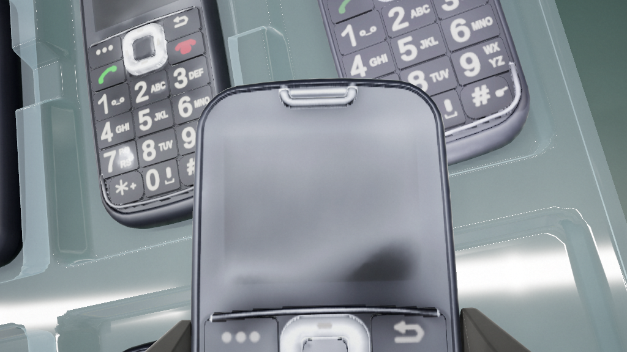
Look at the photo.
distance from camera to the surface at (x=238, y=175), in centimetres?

11.2 centimetres.

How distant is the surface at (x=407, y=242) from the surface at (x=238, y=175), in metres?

0.037 metres.

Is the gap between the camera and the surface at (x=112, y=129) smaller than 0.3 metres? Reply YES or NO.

YES.

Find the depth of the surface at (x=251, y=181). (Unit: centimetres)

11.2 centimetres.

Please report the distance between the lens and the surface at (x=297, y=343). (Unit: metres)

0.106 metres.

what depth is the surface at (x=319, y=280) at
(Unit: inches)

4.3 inches.

